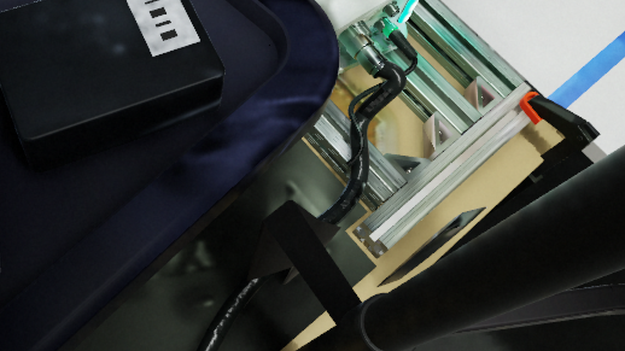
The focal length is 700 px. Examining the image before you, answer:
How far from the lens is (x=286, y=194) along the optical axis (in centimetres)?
76.5

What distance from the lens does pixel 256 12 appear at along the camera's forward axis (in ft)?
1.907

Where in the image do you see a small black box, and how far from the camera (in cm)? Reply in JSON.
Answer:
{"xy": [64, 88], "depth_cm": 47.2}

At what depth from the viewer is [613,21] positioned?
0.925 metres

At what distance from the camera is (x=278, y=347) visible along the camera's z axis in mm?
702

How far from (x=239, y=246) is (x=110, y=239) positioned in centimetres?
27.2

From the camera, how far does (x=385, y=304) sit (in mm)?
425

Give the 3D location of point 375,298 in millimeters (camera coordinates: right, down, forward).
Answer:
(39, 79, 468)

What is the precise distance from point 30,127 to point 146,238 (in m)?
0.110

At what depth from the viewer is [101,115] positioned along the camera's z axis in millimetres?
469

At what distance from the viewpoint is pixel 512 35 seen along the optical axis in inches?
34.72

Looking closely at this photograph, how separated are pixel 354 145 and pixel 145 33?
30.7 cm

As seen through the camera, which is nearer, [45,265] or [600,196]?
[600,196]

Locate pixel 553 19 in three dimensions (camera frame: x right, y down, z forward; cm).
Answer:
(28.9, -19.1, 90.5)

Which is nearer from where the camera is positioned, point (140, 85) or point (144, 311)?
point (140, 85)

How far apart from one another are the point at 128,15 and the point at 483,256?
1.064 ft

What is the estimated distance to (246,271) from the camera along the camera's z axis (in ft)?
2.370

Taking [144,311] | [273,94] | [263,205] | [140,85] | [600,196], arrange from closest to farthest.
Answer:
[600,196] < [140,85] < [273,94] < [144,311] < [263,205]
